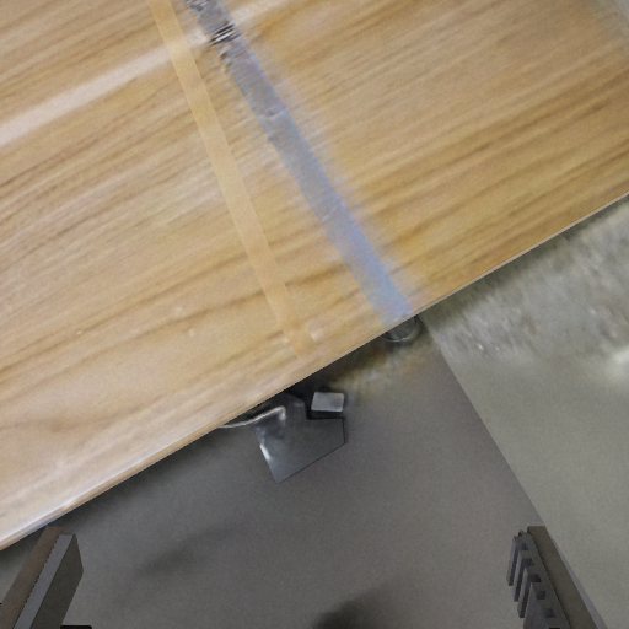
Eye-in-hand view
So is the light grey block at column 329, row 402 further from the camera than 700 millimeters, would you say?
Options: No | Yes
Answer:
Yes
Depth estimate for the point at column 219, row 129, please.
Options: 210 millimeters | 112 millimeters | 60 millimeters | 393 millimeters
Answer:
393 millimeters
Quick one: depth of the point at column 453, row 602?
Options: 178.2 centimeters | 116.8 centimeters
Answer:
116.8 centimeters
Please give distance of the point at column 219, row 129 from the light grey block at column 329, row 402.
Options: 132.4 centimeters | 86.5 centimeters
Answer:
86.5 centimeters
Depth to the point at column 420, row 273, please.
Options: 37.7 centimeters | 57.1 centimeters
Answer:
37.7 centimeters
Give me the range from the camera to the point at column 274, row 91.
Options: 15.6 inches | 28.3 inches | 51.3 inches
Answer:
15.6 inches
